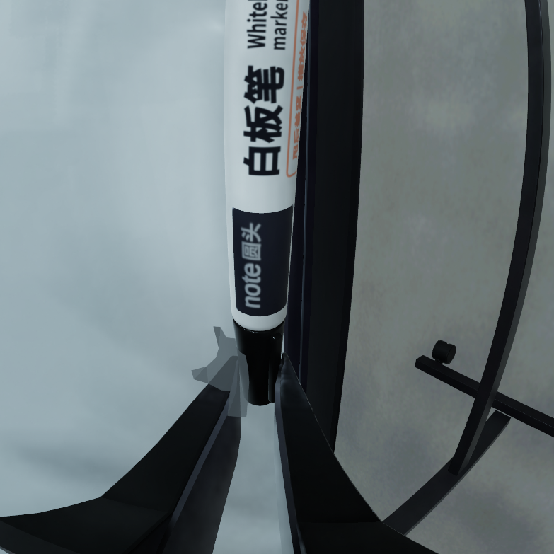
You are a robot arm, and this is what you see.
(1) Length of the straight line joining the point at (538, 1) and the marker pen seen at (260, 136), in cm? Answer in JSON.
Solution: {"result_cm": 45.7}
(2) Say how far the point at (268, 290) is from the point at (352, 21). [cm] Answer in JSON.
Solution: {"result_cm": 10.3}
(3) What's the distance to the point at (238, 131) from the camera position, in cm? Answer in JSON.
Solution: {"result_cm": 6.4}
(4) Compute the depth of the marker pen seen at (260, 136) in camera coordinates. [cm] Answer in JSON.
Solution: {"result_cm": 6.4}
